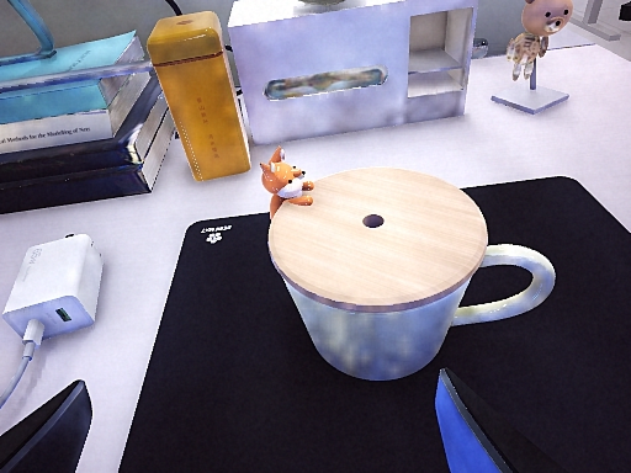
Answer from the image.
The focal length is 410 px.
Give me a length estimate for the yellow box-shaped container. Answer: 11.0 cm
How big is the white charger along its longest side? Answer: 7.2 cm
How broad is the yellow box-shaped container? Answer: 5.8 cm
